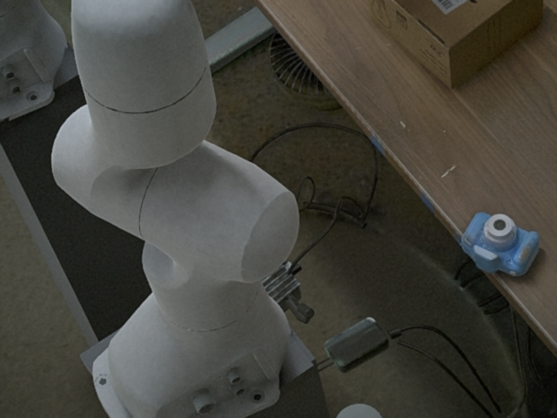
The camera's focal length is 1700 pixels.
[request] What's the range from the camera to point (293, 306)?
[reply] ~2.50 m
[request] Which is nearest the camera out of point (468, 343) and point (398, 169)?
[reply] Point (398, 169)
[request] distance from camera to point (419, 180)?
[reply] ~1.98 m
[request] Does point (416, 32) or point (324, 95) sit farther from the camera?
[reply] Point (324, 95)
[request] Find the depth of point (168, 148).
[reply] ~1.46 m
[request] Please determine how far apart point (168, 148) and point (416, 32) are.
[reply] ~0.63 m
